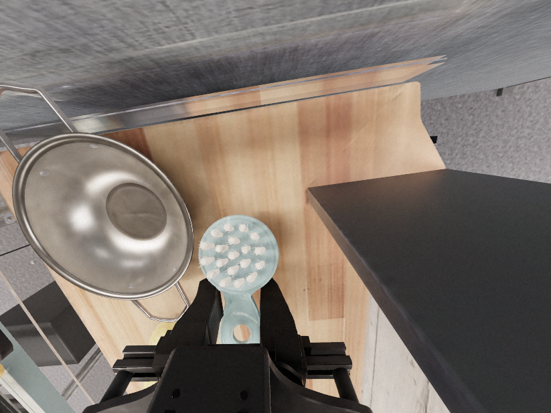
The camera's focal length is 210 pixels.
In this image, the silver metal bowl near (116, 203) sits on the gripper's left.
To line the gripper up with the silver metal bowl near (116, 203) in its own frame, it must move 5.3 centimetres up.
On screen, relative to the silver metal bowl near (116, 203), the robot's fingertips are lower.
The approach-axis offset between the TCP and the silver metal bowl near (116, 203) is 3.3 centimetres.
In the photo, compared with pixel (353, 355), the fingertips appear higher.
